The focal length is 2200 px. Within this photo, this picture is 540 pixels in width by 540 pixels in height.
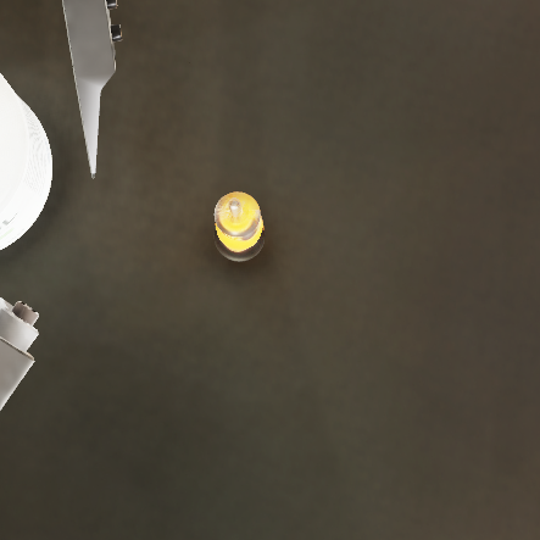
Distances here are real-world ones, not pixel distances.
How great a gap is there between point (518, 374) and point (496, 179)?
0.213 feet

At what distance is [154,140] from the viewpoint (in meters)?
0.730

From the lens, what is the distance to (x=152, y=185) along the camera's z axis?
729 mm

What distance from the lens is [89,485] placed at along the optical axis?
724mm

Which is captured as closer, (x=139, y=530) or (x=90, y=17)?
(x=90, y=17)

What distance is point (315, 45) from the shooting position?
2.402ft

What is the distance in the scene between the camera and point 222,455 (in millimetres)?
726

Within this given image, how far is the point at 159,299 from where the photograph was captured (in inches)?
28.65

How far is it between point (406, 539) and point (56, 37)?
7.96 inches

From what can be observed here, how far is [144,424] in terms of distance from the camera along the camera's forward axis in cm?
72.6

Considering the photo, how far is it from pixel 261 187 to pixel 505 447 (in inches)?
4.65

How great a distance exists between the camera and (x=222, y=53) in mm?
732

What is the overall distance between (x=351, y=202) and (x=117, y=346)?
91mm

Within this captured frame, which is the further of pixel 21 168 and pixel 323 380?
pixel 323 380

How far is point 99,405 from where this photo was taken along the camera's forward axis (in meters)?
0.726

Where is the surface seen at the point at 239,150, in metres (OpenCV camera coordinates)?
(-0.010, -0.040, 0.730)

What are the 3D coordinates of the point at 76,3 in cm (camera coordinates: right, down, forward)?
(-5.7, -7.8, 64.7)

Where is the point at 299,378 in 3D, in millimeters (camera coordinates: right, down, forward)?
(10, 36, 727)

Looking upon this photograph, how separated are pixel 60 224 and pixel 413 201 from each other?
0.117 metres

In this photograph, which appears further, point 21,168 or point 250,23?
point 250,23

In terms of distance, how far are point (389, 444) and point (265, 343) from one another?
0.174 feet
